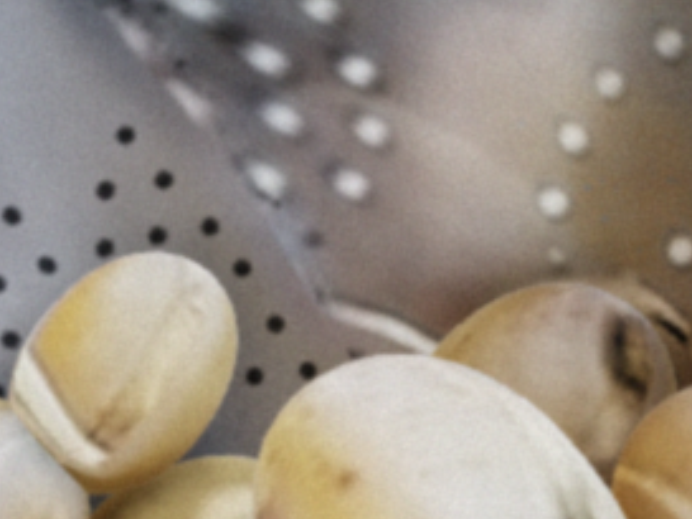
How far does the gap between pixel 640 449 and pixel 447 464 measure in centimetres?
4.9

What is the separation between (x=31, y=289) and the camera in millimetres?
206

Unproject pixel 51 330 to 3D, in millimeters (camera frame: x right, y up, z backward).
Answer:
(-47, -11, -180)

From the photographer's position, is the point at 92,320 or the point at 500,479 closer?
the point at 500,479

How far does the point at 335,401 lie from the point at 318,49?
92 millimetres

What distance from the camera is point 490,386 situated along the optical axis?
14.4 cm

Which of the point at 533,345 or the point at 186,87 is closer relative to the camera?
the point at 533,345

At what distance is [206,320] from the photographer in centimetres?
19.0

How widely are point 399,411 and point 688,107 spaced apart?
9.1 cm

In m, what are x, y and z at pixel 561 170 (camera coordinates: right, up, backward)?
(0.039, 0.016, -0.212)

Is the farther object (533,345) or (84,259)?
(84,259)

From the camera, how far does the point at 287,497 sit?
0.136 meters

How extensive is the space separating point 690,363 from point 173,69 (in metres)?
0.106

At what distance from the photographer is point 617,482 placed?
0.170 metres

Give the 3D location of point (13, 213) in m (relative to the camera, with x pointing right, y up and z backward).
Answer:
(-0.059, 0.008, -0.204)

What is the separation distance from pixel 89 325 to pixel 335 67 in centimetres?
7.0

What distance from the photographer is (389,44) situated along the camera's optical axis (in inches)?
8.45

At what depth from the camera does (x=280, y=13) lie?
0.700ft

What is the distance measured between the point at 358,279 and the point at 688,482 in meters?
0.084

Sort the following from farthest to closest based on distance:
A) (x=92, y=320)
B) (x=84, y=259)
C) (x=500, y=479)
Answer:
(x=84, y=259), (x=92, y=320), (x=500, y=479)

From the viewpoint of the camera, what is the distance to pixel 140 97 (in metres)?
0.211

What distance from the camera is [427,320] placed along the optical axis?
22.2 cm

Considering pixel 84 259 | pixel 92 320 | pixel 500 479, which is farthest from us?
pixel 84 259
